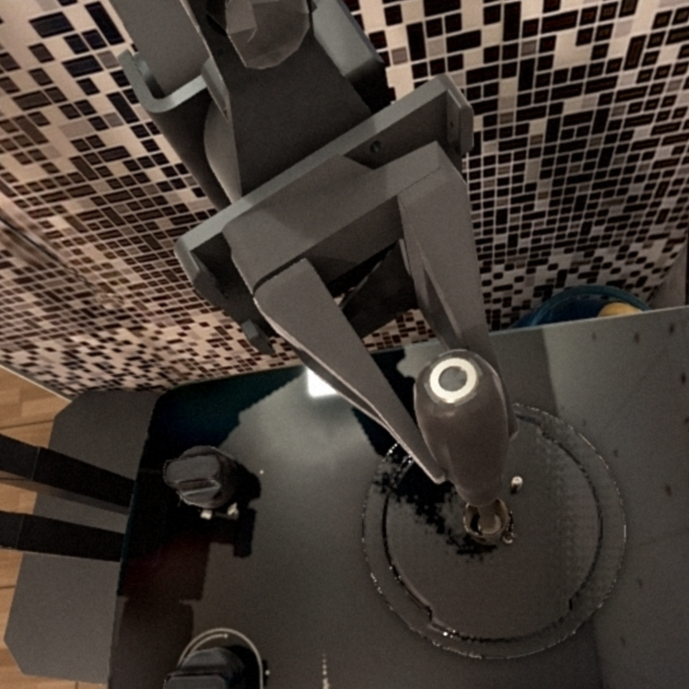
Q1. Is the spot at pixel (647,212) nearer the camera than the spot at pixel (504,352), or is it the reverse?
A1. the spot at pixel (504,352)

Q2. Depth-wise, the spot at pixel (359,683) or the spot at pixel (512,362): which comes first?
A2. the spot at pixel (359,683)

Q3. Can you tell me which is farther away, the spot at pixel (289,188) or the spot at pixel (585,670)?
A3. the spot at pixel (585,670)

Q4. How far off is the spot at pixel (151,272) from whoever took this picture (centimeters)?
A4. 89.6 cm

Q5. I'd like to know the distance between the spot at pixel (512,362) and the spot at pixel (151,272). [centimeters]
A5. 68.6 cm

